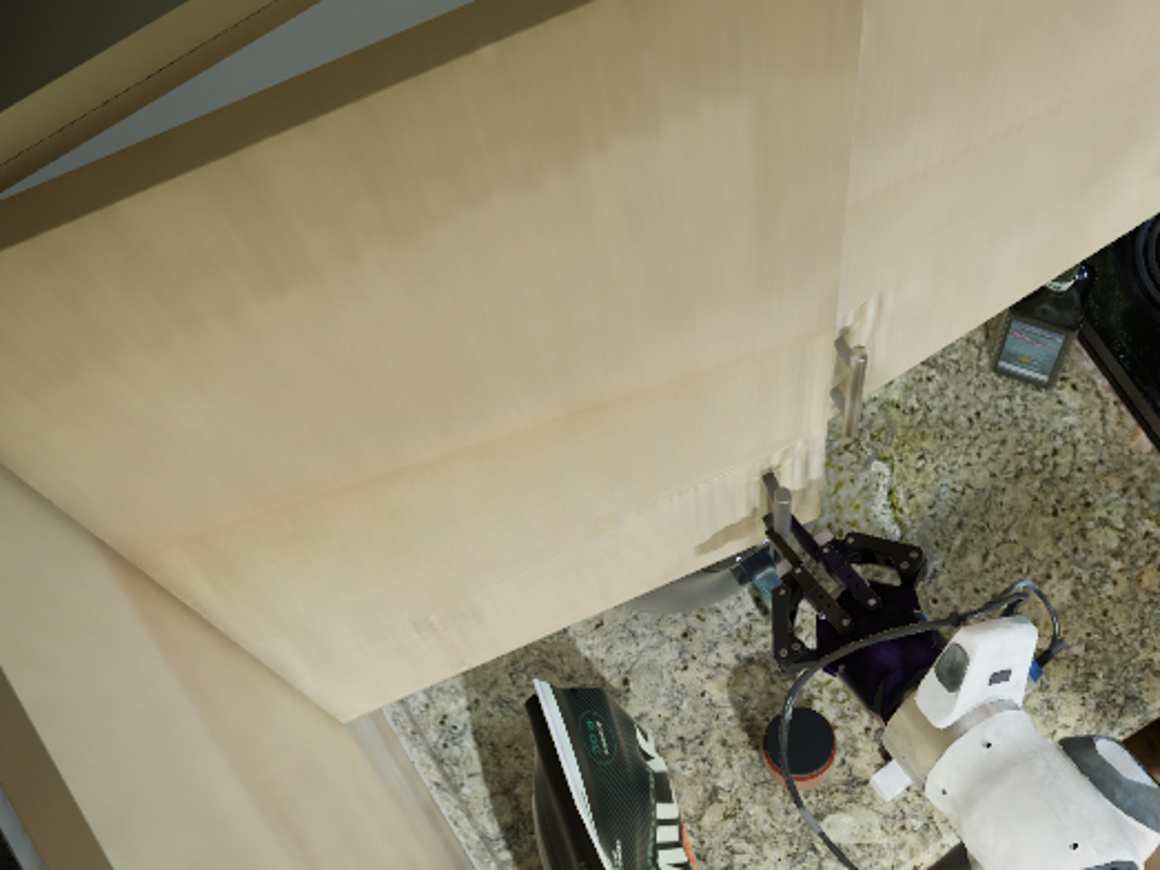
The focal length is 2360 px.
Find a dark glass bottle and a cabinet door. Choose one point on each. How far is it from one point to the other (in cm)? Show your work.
Dark glass bottle: pixel (1056, 305), depth ≈ 224.6 cm
Cabinet door: pixel (573, 340), depth ≈ 118.6 cm
Difference across the image ≈ 44.7 cm
Depth difference = 224.6 - 118.6 = 106.0 cm
Distance = √(difference across the image² + depth difference²) = √(44.7² + 106.0²) = 115.0 cm
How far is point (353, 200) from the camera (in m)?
0.914
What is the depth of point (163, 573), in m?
1.266
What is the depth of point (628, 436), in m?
1.396
